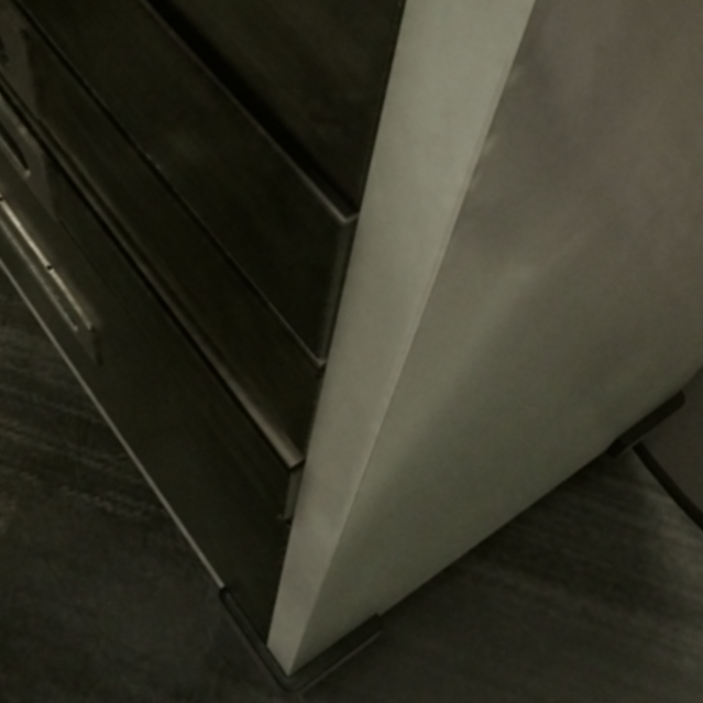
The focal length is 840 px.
the drawer at pixel (283, 226) depth from viewpoint (metres) ... 0.267
the point at (296, 112) or the point at (168, 555) nearer camera ... point at (296, 112)
farther one between the point at (83, 504) and the point at (385, 227) ... point at (83, 504)
